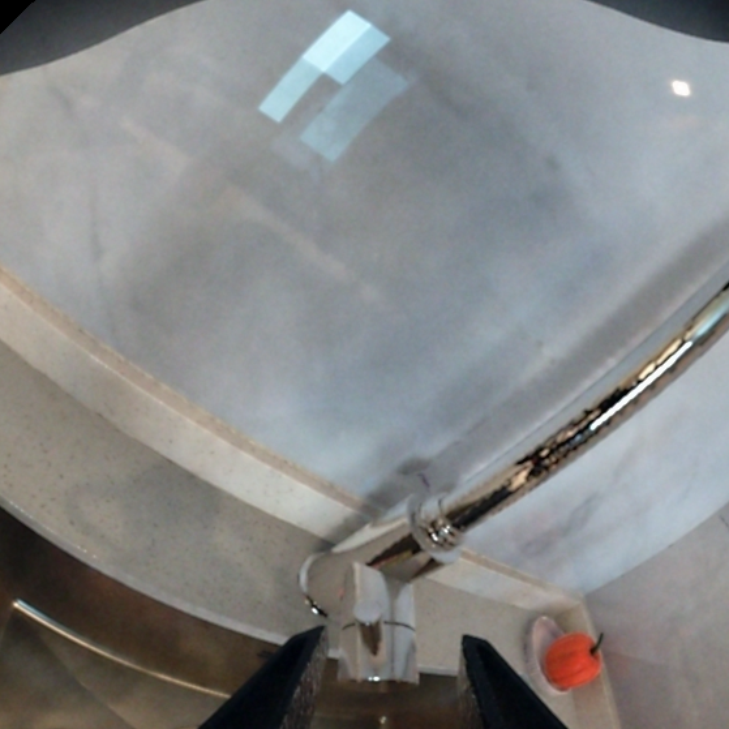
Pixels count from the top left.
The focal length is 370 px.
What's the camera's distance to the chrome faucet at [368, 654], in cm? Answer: 11.5
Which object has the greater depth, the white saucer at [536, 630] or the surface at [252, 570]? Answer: white saucer at [536, 630]
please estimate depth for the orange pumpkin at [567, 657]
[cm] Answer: 25.6
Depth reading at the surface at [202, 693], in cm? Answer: 24.6
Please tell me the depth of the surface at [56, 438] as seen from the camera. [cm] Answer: 16.7
